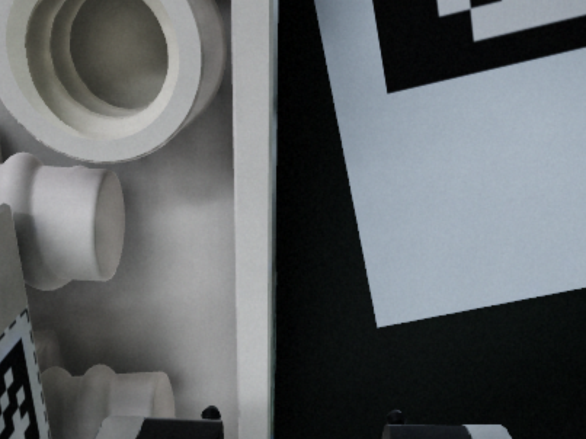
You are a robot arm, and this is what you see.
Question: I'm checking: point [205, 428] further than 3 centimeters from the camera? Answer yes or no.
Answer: Yes

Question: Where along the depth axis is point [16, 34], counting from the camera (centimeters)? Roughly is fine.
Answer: About 9 centimeters

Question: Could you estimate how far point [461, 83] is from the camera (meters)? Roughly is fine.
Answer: About 0.12 meters

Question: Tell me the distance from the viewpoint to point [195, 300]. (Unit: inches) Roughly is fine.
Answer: About 5 inches

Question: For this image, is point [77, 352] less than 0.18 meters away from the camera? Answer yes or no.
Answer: Yes

